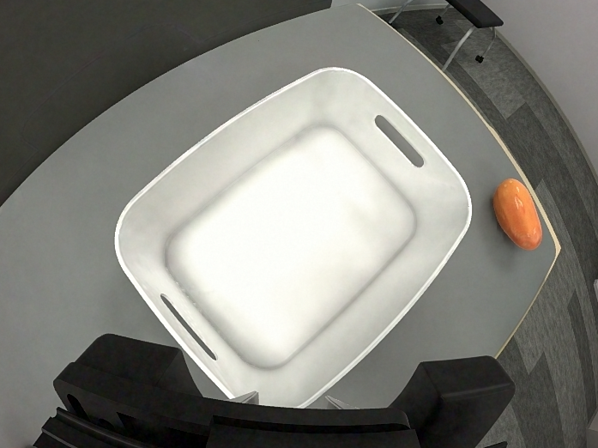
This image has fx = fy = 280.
- fingertips to the orange oval fruit at (507, 200), full move in tool frame pls
[centimetres] Round it.
= right by 28, up by 9 and forward by 20
- Up or down from the gripper's aim in the wrist cam: how far to the white box at (333, 215), in centimetres? Round it.
= up by 6
- Q: in the gripper's own frame, how should the end effector translate to align with the point at (327, 232), in centimetres? Round it.
= right by 3 and up by 5
- how much do we shift the wrist sideways to center the fingers on the white box at (333, 215)
[centimetres] Round it.
= right by 4
- How far does the white box at (333, 215) lie from the point of view of this shot, in centimetres? Round it.
= 30
- Distance between end-effector fingertips and the point at (425, 319), in centimetres? Round it.
= 22
- how far ahead of the gripper tips is the point at (221, 334) along its axis
[centimetres] Round it.
= 11
